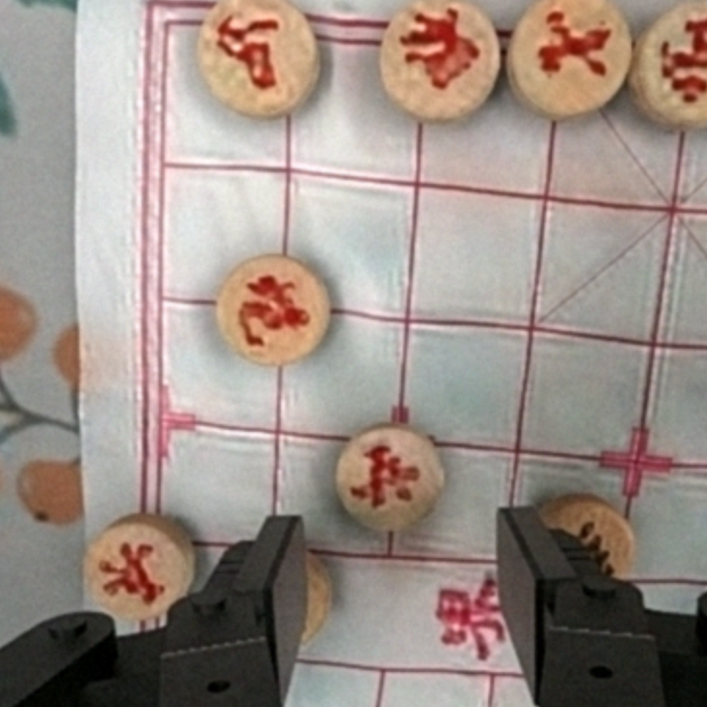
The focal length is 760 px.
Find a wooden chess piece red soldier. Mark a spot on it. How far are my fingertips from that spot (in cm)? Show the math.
Where the fingertips would meet: pixel (401, 566), depth ≈ 15.1 cm
Wooden chess piece red soldier: pixel (392, 481), depth ≈ 17.5 cm
Ahead = object depth - fingertip depth = 17.5 - 15.1 = 2.4 cm
Right of the fingertips ≈ -0.2 cm
Down from the fingertips ≈ -1.5 cm
Distance = √(ahead² + right² + down²) = √(2.4² + (-0.2)² + (-1.5)²) = 2.8 cm
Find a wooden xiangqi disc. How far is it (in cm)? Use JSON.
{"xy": [694, 64], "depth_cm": 15.7}
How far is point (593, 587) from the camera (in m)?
0.108
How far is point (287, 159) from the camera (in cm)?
17.1
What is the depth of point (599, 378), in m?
0.180
